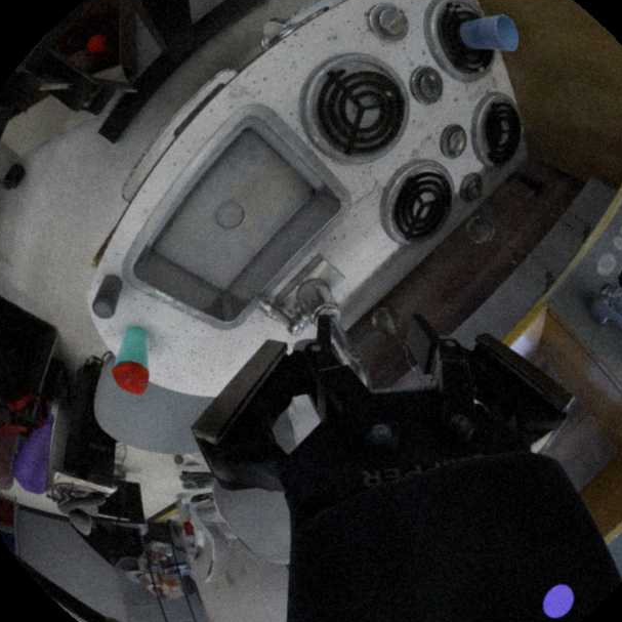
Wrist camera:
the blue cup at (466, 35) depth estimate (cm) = 17
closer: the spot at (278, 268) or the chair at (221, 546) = spot at (278, 268)
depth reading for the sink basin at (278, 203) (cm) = 36
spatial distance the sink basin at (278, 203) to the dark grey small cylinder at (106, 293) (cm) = 25
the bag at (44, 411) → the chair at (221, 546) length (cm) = 141
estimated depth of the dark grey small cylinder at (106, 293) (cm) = 23
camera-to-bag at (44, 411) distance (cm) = 52
